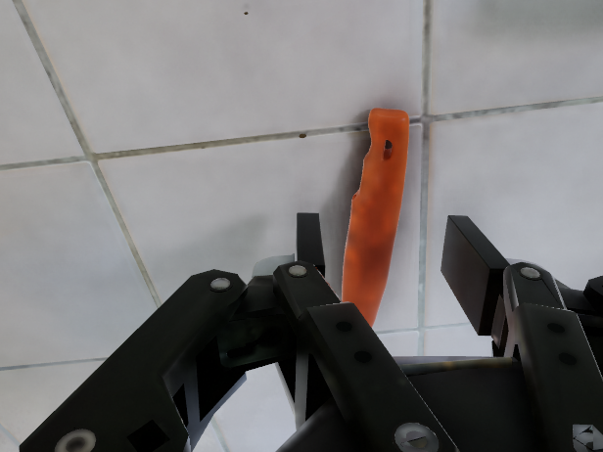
forward end effector travel left to the orange handled slotted spatula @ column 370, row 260:
0.5cm
pixel column 65, row 238 separation from fingertips:
11.8cm
the orange handled slotted spatula lateral displacement from the fingertips:
Left by 0.3cm
gripper move toward pixel column 453, row 175:
Right by 2.7cm, up by 1.9cm, forward by 1.0cm
